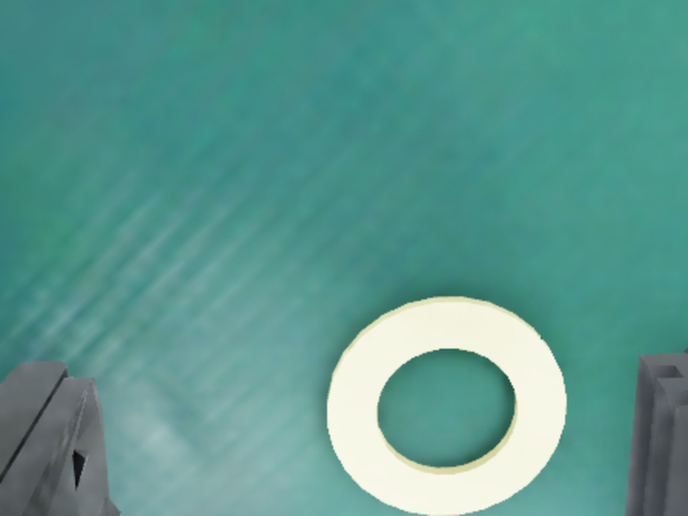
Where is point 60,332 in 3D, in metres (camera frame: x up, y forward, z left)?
(-0.007, 0.092, 0.027)

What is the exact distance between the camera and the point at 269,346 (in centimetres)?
9.3

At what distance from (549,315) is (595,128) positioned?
1.9cm

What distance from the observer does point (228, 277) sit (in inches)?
3.56

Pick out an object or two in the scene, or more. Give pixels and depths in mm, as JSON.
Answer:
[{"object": "pale yellow ring", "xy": [507, 478], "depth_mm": 96}]

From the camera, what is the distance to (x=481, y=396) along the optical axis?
0.095m

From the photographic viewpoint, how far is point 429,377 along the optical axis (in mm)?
94

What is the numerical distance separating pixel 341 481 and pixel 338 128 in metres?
0.037

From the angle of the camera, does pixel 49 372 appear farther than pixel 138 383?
No

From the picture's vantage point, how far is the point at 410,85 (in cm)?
8.4

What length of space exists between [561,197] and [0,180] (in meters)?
0.051

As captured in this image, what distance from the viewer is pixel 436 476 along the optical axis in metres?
0.096

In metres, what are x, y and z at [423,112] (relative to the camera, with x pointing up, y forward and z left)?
(0.013, 0.085, -0.007)

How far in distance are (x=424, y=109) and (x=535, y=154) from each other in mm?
11

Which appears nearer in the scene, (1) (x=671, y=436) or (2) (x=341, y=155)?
(1) (x=671, y=436)

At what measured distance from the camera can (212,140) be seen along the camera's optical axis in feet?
0.282

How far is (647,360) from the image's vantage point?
0.227 ft
